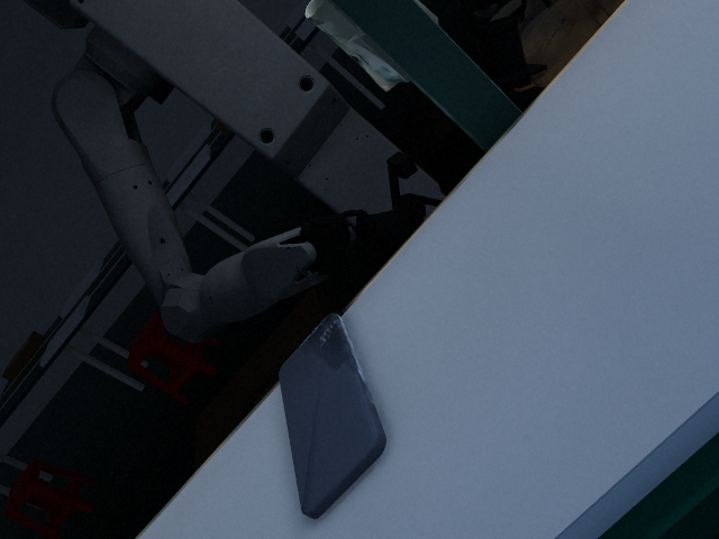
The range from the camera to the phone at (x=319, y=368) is 52.5 cm.
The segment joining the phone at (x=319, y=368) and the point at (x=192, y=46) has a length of 80.3 cm.
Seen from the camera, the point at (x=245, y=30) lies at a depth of 115.1 cm.
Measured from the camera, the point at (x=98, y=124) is 118.4 cm away.
